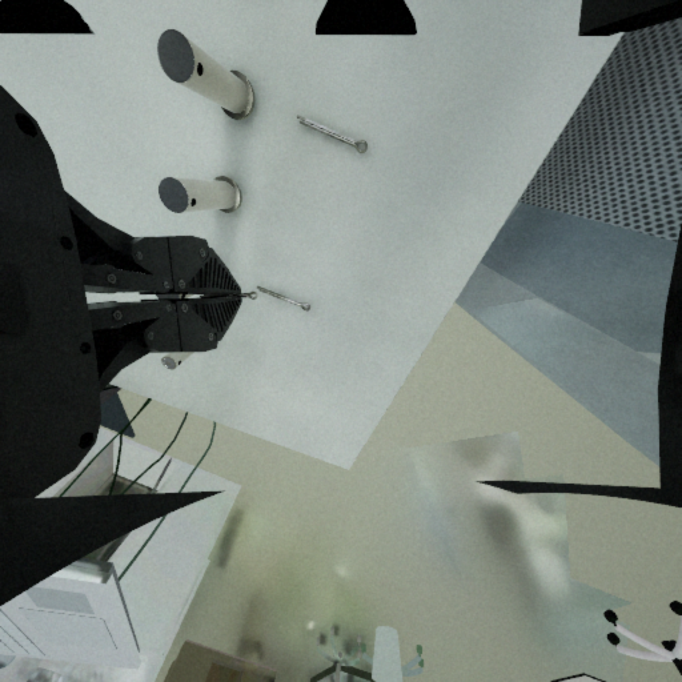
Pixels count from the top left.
Query: What distance is the cotter pin at [337, 136] from the camera at? Roughly is fine. Tell me briefly.
Result: Roughly 19 cm.
Query: Which is farther from the spot the photo was taken from, pixel [69, 620] or pixel [239, 179]? Tell me briefly.
Result: Pixel [69, 620] is farther.
Query: Estimate the extra distance from the camera to pixel [350, 79] compared with pixel [21, 325]. Roughly is fine. Tell me briefly.
Result: by 13 cm
Query: is the camera less than 50 cm away from pixel [610, 116]
Result: Yes
Query: Pixel [227, 19] or pixel [73, 105]: which one is nearer the camera? Tell me briefly.
Result: Pixel [227, 19] is nearer the lens.
